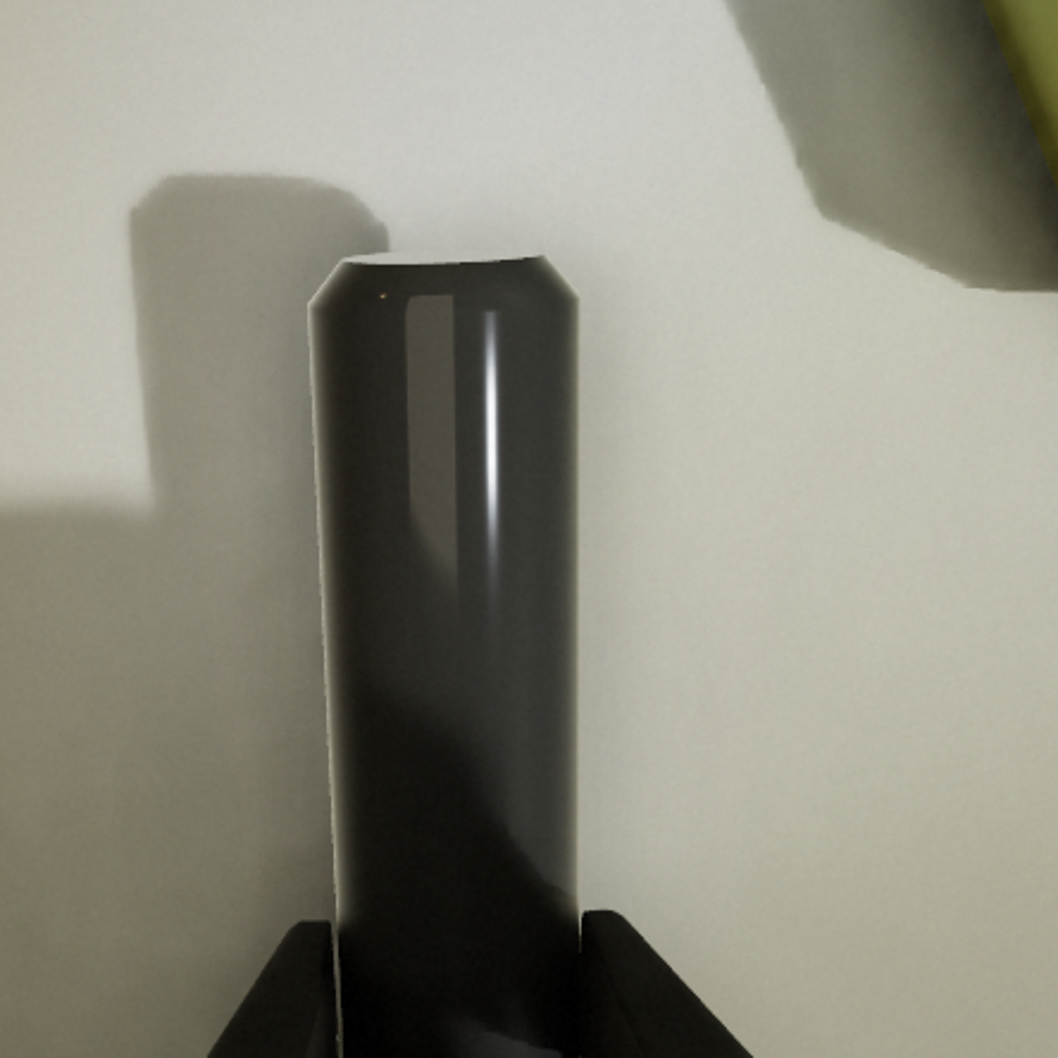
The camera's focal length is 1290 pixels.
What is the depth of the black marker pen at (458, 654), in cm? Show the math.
Actual size ≈ 1.8 cm
Endpoints: (324, 654), (579, 654)
Apparent size = 579 - 324 = 255 px
Depth = focal length × actual size / apparent size = 1290 × 1.8 / 255 = 9.1 cm
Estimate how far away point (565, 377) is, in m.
0.087
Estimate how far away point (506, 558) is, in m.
0.086
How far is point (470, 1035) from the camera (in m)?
0.094
